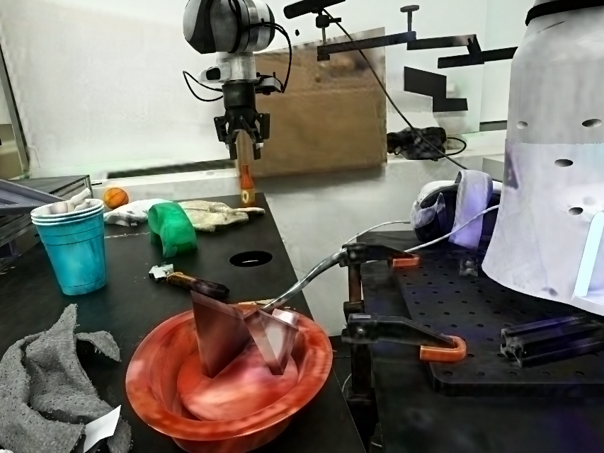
**Question:** What depth would a depth sensor at the camera report for the grey towel at pixel [35, 390]?
**Answer:** About 37.1 cm.

**Question:** Tell me whether the toy sauce bottle at pixel [248, 195] is closer to the camera than the reddish-brown triangular shard at pixel [229, 323].
**Answer:** Nope

**Question:** closer to camera: the clamp at pixel [406, 333] or the beige towel at pixel [226, 218]?
**Answer:** The clamp is closest.

**Question:** Of the two, the spot at pixel [568, 256] and the spot at pixel [539, 440], which is closest to the camera?
**Answer:** The nearer one is the spot at pixel [539, 440].

**Question:** depth from camera for the spot at pixel [408, 243]
**Answer:** Close to 69.8 cm.

**Question:** Which is nearer in depth, the spot at pixel [247, 35] or the spot at pixel [246, 448]?
**Answer:** It's the spot at pixel [246, 448].

**Question:** Depth of the spot at pixel [576, 294] from the viewer?
**Answer:** Estimated at 37.9 cm.

